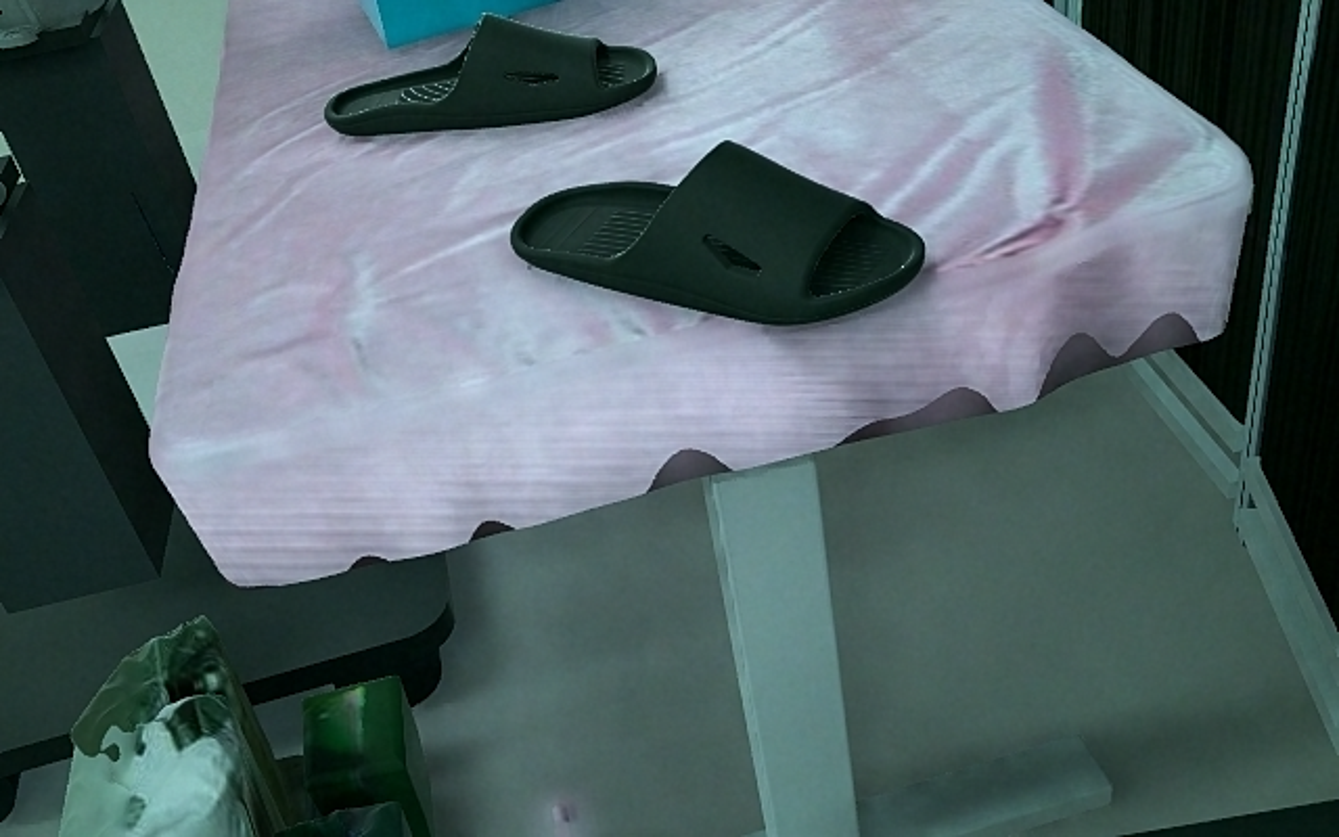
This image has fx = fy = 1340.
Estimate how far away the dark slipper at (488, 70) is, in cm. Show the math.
Real span ≈ 8.9 cm
Opposite edges: (485, 12), (492, 127)
Span in the image = sqrt((492 - 485)^2 + (127 - 12)^2) = 115 px
Depth = focal length * real span / span in the image = 1340 * 8.9 / 115 = 103.7 cm
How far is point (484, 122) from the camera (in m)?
1.07
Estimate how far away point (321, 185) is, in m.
1.04
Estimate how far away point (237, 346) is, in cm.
86.2
